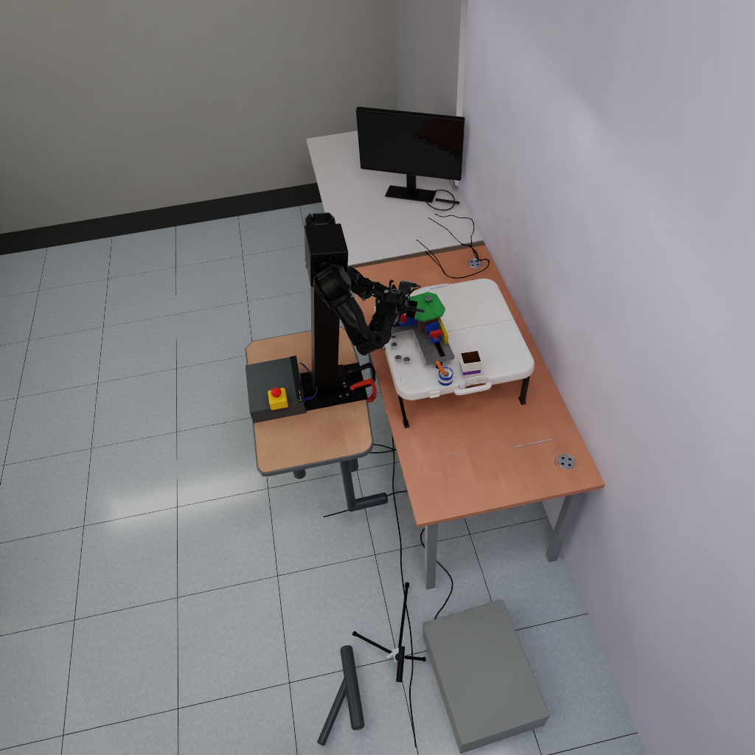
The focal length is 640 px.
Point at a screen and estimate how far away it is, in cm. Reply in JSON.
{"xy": [392, 152], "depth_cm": 328.1}
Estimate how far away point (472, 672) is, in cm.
244.6
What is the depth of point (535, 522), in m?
2.999
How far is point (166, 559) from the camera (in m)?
2.974
